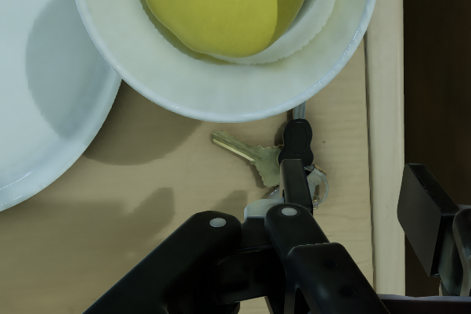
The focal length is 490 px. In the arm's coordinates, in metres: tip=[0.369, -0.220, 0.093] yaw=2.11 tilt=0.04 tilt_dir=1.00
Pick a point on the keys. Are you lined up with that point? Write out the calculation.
Keys: at (296, 126)
Going straight down, the gripper lands at: (316, 99)
Error right in the picture ≈ -0.011 m
Error up in the picture ≈ -0.012 m
Picture right, in the arm's axes = (cos(yaw), sin(yaw)) = (cos(2.11), sin(2.11)) = (-0.513, 0.858)
Picture up, in the arm's axes = (-sin(yaw), cos(yaw)) = (-0.858, -0.513)
Move = error right × picture right + error up × picture up = -0.011 × (-0.513, 0.858) + (-0.012) × (-0.858, -0.513) = (0.016, -0.003) m
New position = tip + move = (0.369, -0.220) + (0.016, -0.003) = (0.385, -0.223) m
Length of the move = √(0.016² + (-0.003)²) = 0.016 m
Lined up (within 0.02 m)? 0.016 < 0.02, so yes
